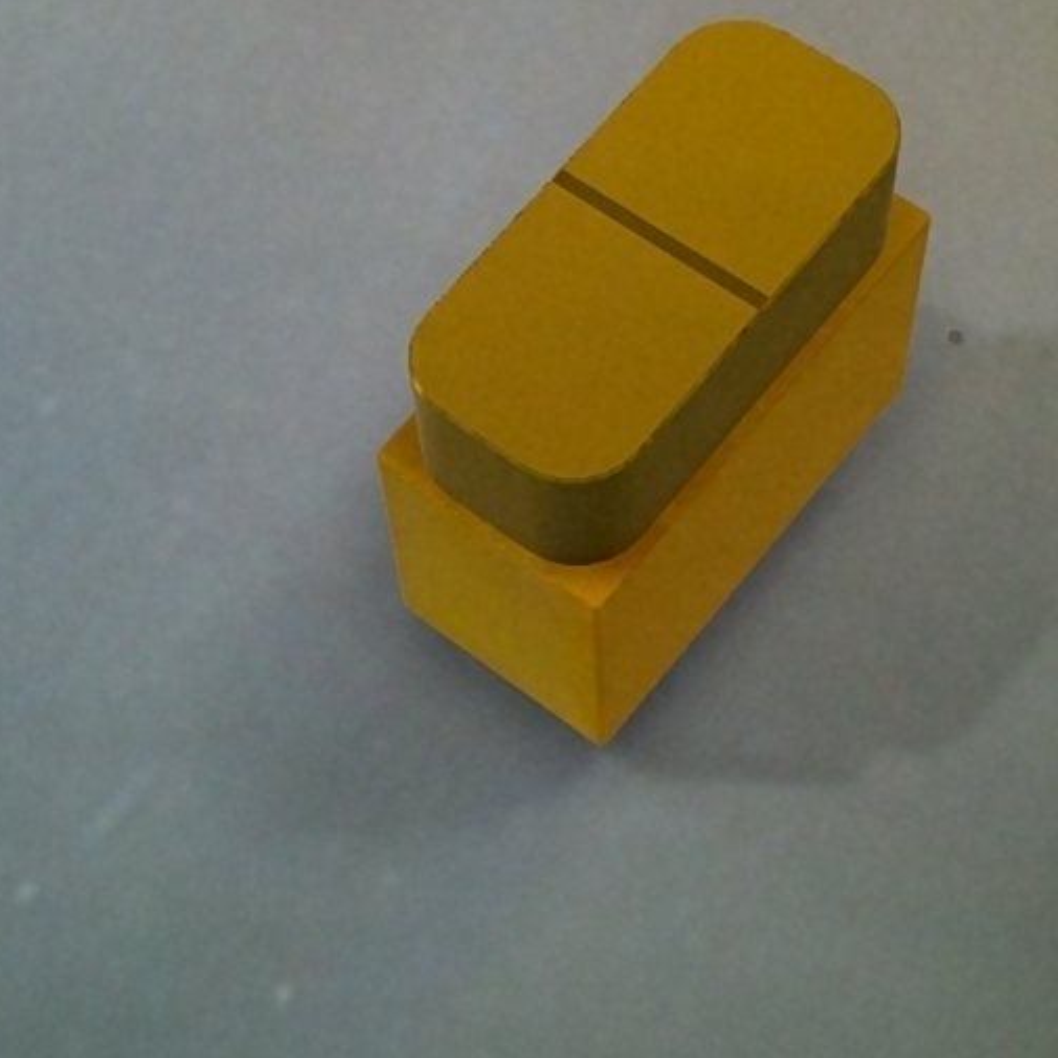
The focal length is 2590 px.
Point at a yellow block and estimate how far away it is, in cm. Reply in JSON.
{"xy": [642, 323], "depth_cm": 26.5}
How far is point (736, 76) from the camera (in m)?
0.28
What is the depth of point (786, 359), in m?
0.28
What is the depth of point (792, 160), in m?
0.27
